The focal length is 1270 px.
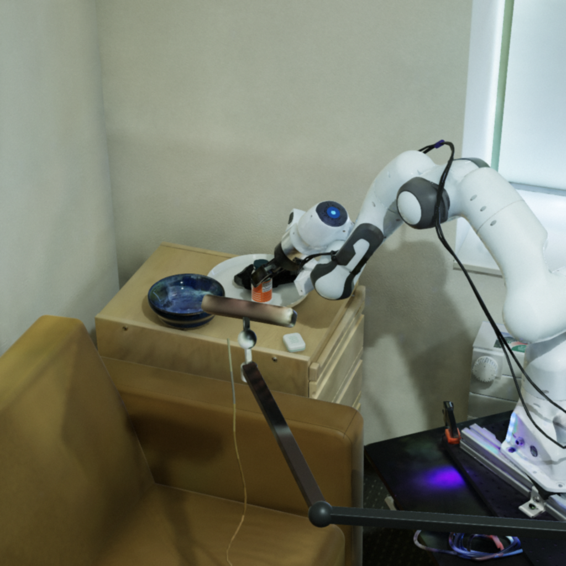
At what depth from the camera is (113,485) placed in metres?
2.831

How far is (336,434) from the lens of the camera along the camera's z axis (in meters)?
2.733

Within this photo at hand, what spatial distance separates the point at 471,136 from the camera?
3133mm

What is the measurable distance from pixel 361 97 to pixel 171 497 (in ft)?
3.452

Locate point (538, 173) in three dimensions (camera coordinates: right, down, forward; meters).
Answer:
(0.685, -0.294, 3.404)

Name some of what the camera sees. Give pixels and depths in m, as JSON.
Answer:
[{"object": "blue bowl", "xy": [172, 292], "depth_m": 3.091}, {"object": "white rounded box", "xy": [295, 339], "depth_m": 2.942}, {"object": "thermostat knob", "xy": [485, 372], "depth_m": 3.135}]

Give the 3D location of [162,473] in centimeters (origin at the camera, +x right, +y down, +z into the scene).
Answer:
(-28.2, 44.6, 297.9)

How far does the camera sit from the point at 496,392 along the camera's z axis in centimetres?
320.9

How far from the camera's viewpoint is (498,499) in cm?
245.9

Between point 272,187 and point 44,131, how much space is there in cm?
60.3

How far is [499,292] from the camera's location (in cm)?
320.6

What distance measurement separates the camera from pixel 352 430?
2.751m

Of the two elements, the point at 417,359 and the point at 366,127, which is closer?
the point at 366,127

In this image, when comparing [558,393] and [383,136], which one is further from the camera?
[383,136]

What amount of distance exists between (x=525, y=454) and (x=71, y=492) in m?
0.953

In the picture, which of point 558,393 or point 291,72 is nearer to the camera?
point 558,393

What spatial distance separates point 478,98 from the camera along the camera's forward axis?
313.8 centimetres

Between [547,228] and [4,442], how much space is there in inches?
61.34
